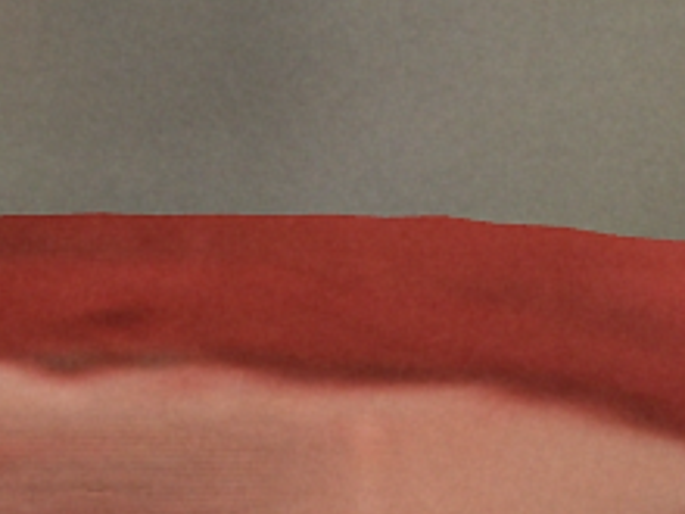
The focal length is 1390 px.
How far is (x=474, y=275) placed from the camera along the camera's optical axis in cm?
8.0

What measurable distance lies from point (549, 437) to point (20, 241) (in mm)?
34

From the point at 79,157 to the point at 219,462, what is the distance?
0.268 feet

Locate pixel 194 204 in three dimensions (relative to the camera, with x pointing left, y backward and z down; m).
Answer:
(0.015, -0.140, -0.005)

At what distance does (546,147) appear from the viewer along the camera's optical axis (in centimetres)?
14.3

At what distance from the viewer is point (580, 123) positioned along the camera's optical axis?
0.142m

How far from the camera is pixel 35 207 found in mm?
138

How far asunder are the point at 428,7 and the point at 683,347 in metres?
0.069

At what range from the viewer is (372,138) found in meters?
0.140

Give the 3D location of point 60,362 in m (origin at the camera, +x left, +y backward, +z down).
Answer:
(0.014, -0.067, 0.005)

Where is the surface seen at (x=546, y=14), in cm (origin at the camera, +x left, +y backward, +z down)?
(-1.9, -13.7, -2.3)

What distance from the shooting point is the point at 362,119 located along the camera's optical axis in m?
0.139

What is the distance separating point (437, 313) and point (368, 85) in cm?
6.6

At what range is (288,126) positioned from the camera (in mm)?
138

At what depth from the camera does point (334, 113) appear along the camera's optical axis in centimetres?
13.8

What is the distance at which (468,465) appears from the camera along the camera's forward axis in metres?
0.061
